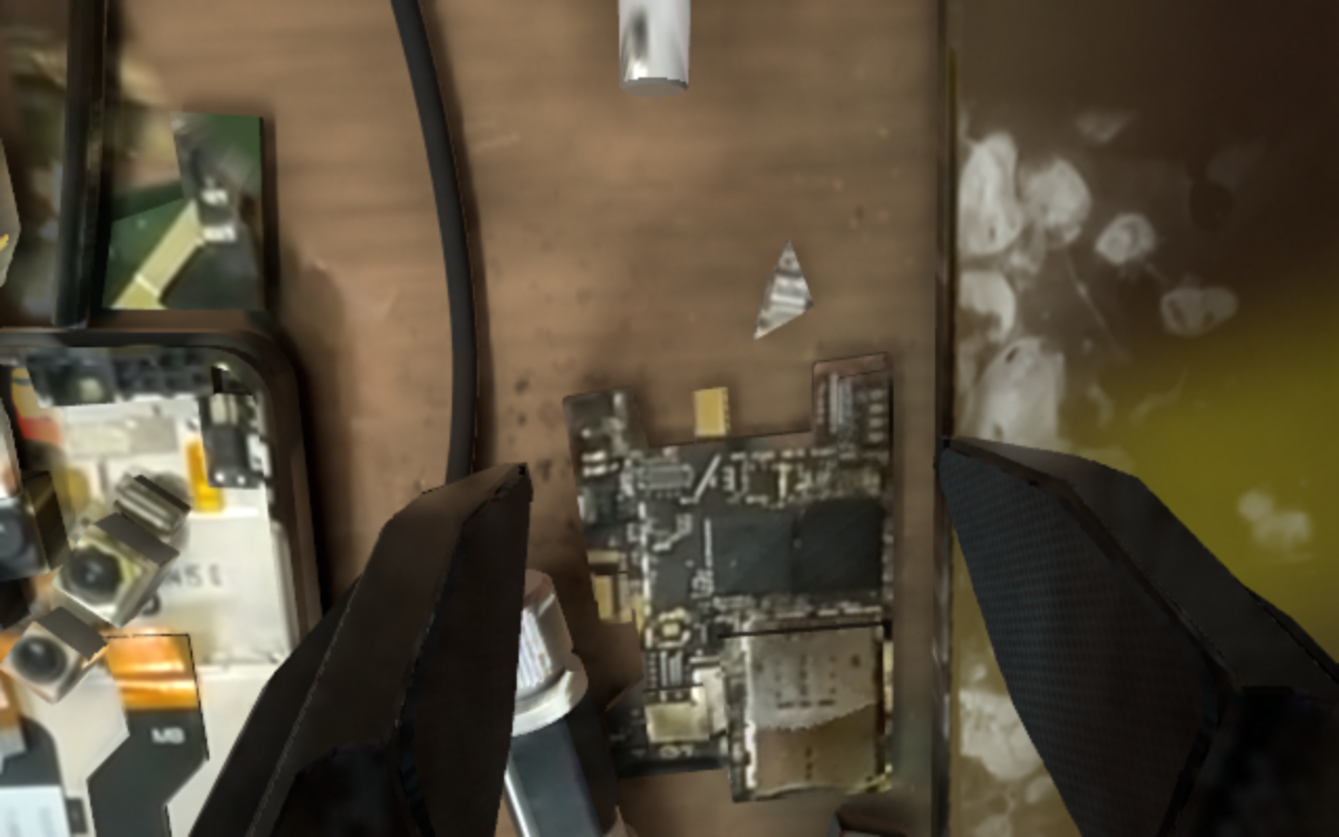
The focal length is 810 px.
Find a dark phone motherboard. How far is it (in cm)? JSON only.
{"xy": [808, 586], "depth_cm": 12.1}
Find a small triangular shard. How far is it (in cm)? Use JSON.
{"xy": [796, 293], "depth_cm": 11.2}
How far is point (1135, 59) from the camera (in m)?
0.106
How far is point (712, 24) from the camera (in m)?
0.107
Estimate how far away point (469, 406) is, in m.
0.112
